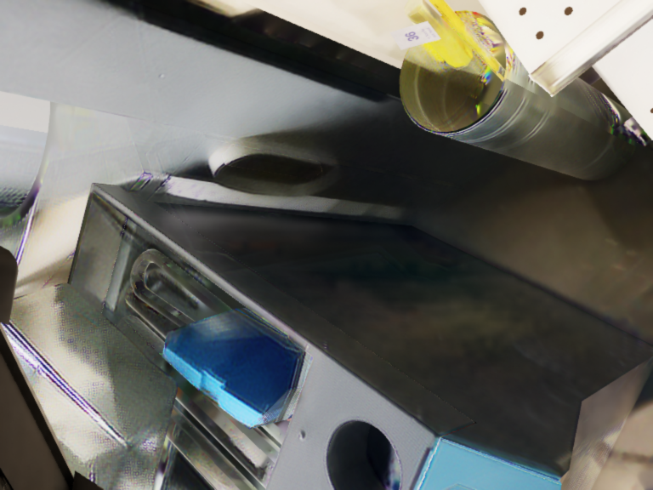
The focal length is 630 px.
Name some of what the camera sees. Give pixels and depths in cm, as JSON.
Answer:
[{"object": "yellow rod", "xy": [445, 38], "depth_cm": 83.2}]

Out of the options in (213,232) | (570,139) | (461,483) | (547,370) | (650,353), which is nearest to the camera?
(461,483)

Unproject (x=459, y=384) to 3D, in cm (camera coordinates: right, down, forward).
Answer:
(14.9, 15.6, 70.8)

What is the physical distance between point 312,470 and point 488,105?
0.700m

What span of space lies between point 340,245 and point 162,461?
46.0 centimetres

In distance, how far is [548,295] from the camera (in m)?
1.316

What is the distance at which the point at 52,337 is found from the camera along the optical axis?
0.799 meters

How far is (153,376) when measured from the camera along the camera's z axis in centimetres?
70.6

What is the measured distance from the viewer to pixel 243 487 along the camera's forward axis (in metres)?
0.803

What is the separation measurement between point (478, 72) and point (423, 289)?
14.20 inches

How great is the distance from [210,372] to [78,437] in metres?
0.172

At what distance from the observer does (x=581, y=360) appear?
95.2 cm

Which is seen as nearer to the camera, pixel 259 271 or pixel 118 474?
pixel 118 474

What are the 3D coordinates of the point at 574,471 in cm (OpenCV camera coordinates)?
(38.8, 35.5, 99.1)

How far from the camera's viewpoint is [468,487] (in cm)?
57.5

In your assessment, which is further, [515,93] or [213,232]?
[213,232]

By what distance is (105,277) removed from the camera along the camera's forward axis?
3.475 ft

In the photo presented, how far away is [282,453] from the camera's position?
0.702 meters
